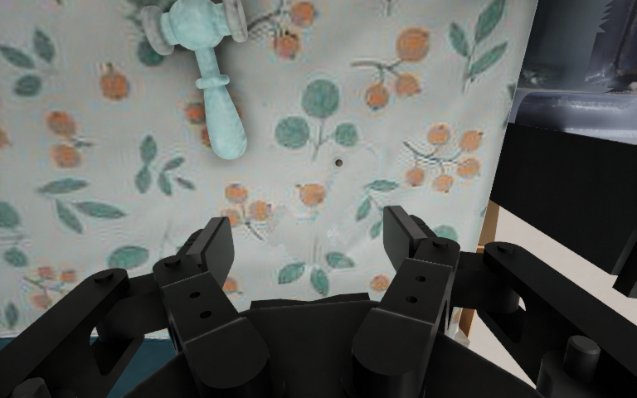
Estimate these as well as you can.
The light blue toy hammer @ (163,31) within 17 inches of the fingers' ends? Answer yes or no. Yes
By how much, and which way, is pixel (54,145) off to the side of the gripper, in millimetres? Looks like 229 millimetres left.
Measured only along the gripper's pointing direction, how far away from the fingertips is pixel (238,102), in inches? About 6.6 inches, forward only.
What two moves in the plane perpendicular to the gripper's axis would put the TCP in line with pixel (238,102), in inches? Shift 2.3 inches left and 2.0 inches up.
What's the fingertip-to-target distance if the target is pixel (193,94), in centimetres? 20.2 centimetres from the fingertips.
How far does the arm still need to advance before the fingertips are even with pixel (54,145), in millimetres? About 170 millimetres.
